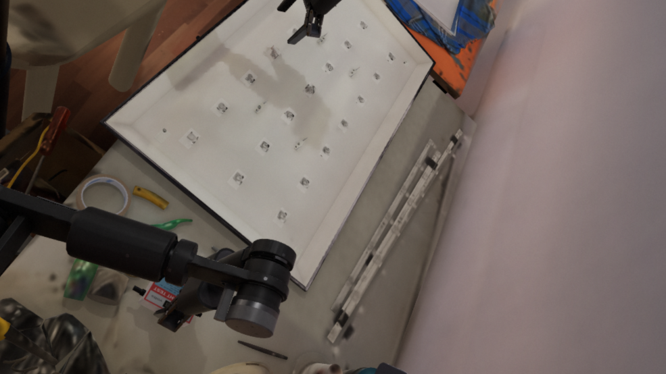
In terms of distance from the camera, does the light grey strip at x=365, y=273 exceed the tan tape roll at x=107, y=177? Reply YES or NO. YES
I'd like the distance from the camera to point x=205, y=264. I'd estimate 0.54 m.
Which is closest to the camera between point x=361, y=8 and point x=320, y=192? Point x=320, y=192.
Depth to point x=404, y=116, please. Estimated at 1.40 m.
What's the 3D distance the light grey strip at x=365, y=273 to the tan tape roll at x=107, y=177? The distance is about 0.59 m.
